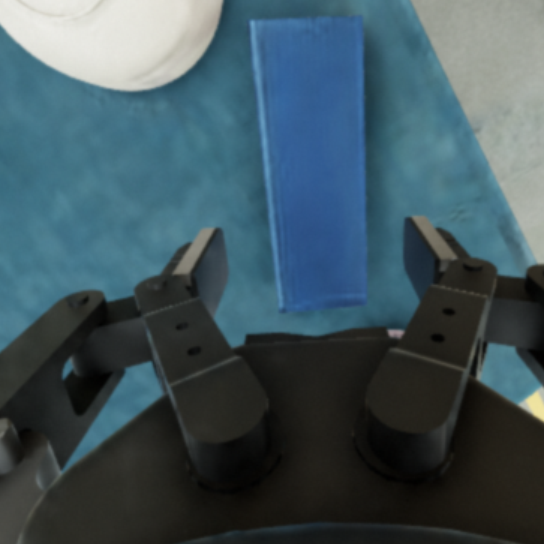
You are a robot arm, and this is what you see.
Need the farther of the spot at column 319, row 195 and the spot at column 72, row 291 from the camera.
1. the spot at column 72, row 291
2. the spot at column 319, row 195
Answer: 1.
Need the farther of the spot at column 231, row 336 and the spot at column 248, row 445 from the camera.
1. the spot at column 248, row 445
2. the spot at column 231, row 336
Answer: 2.
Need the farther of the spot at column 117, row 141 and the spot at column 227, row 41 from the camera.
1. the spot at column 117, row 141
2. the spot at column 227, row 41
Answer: 1.
